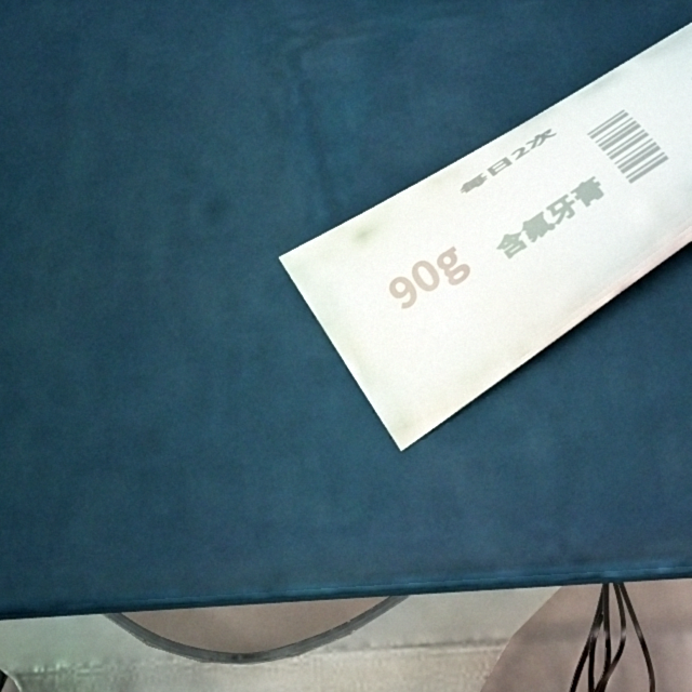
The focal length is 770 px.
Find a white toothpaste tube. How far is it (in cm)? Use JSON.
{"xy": [427, 308], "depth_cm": 16.3}
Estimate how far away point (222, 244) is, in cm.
18.0
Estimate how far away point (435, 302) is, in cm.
16.2
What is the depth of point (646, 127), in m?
0.158
